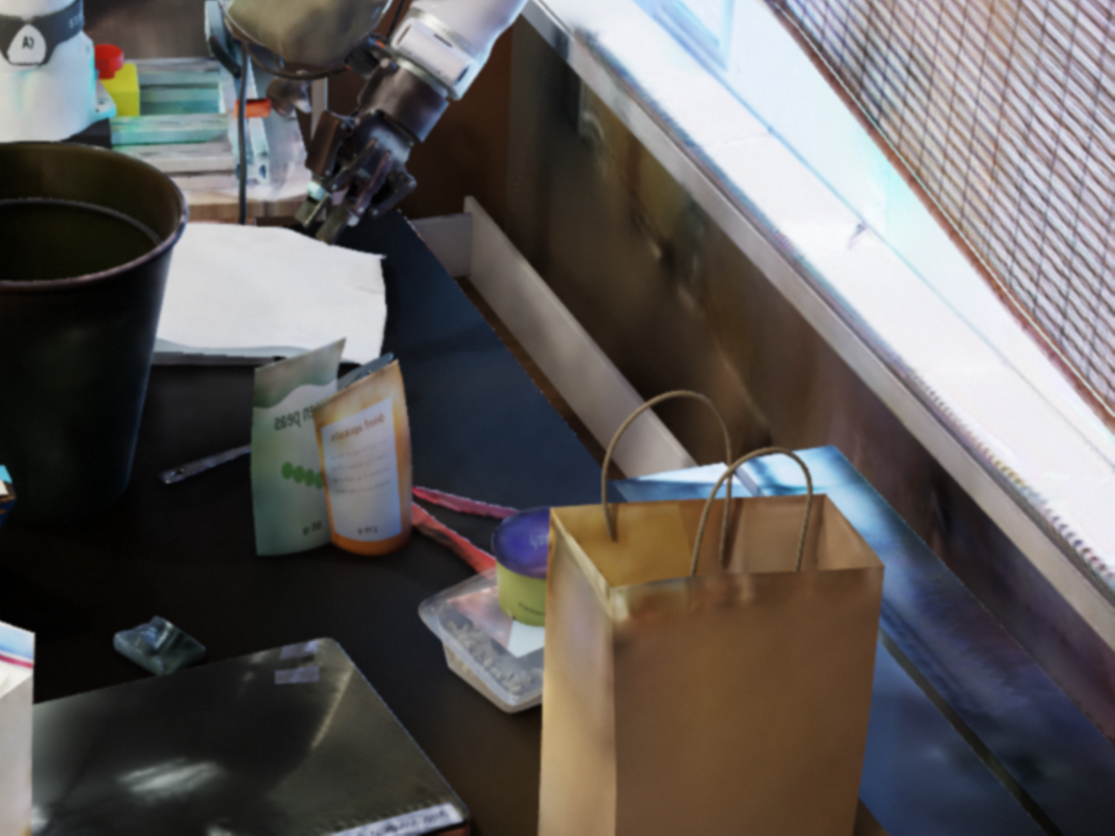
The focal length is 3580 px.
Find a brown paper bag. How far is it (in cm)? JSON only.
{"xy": [699, 730], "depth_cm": 265.9}
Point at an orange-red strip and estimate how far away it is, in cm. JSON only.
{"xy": [477, 554], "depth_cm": 313.6}
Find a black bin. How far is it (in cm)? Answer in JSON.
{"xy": [38, 365], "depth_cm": 306.3}
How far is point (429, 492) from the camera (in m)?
3.237
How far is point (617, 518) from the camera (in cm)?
270.7
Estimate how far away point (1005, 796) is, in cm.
336.8
